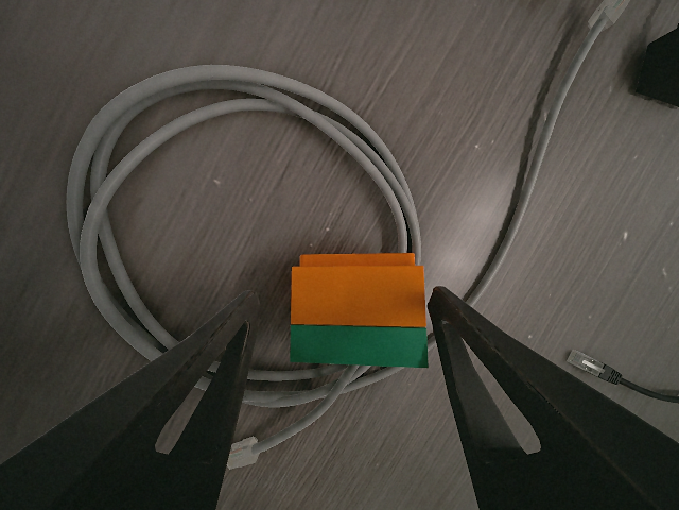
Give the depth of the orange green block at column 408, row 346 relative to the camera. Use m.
About 0.094 meters
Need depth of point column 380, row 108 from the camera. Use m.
About 0.133 meters
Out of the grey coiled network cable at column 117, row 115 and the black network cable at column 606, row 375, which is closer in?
The grey coiled network cable
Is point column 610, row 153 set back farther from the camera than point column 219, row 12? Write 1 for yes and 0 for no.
1
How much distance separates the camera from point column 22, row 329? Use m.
About 0.118 meters
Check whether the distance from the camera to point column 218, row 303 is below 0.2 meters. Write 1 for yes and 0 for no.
1
